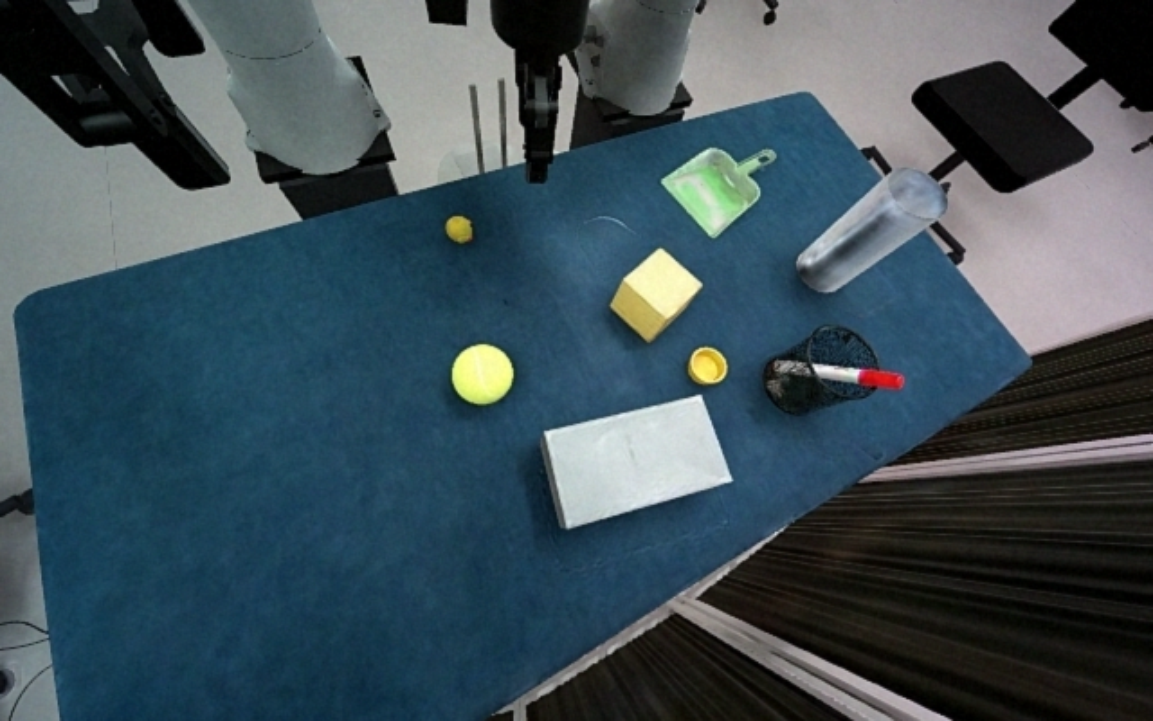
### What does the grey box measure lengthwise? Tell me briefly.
Looks like 183 mm.

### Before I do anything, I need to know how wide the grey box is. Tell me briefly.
roughly 94 mm

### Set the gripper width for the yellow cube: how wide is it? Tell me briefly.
97 mm

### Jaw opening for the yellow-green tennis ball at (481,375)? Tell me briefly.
Around 64 mm across.

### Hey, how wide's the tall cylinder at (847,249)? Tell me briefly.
Somewhere near 71 mm.

